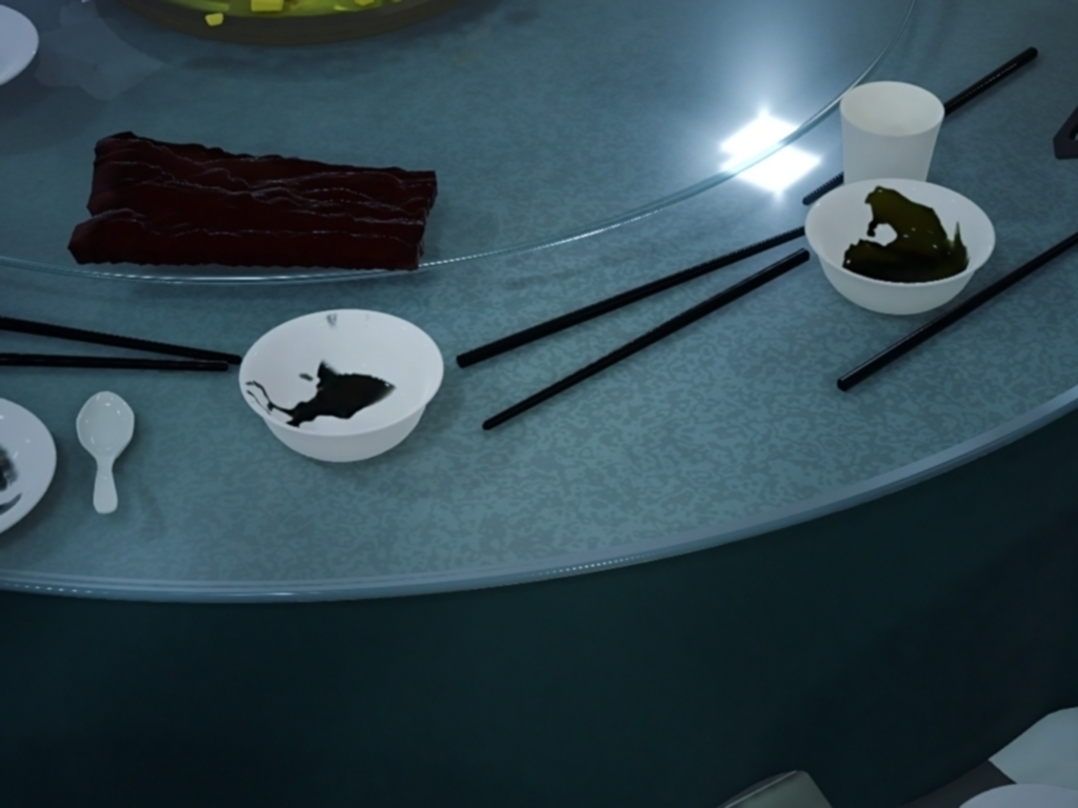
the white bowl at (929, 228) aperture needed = 0.11 m
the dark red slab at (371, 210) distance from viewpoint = 1.44 m
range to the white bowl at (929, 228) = 1.45 m
